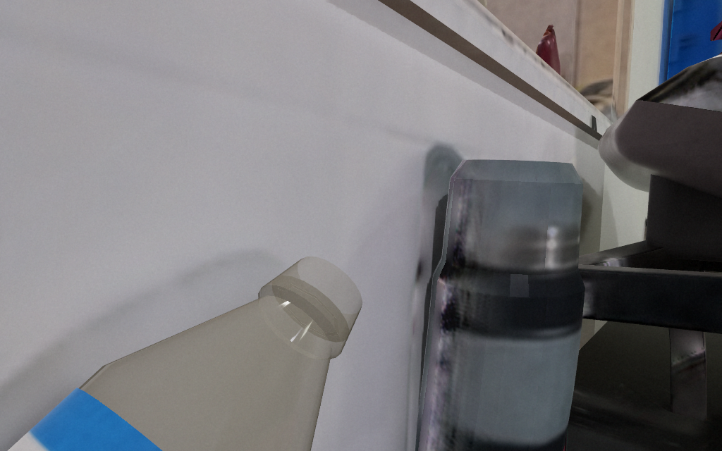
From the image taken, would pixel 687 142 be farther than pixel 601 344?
No

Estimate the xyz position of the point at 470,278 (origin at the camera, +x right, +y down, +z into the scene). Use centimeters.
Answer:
(5.5, 2.7, 23.0)

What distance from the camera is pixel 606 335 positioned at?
2.260ft

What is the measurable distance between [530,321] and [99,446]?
0.614 ft

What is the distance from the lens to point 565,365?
0.228m

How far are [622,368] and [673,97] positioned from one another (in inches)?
14.83

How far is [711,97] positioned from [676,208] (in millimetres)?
133

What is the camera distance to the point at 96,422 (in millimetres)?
89

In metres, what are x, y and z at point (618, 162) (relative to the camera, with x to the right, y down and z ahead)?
(0.247, -0.061, 0.439)

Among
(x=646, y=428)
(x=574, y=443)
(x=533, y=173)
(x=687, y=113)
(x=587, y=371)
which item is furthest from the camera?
(x=587, y=371)

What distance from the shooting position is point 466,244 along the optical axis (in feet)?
0.767

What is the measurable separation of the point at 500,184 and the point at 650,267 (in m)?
0.239

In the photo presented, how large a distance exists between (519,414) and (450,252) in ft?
0.283

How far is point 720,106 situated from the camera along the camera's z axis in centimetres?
27.1

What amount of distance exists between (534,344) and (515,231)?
0.056 metres

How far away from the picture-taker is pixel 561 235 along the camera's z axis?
0.734 feet

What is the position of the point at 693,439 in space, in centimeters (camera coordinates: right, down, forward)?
(27.9, 18.0, 38.3)

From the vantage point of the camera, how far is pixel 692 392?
42.4 cm

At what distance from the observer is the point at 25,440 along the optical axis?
3.67 inches

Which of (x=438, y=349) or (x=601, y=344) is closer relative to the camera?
(x=438, y=349)

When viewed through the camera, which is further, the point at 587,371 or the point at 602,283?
the point at 587,371

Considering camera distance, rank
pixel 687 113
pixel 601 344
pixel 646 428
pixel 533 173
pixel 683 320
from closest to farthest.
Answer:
pixel 533 173
pixel 683 320
pixel 687 113
pixel 646 428
pixel 601 344

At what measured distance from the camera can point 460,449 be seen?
0.237 meters
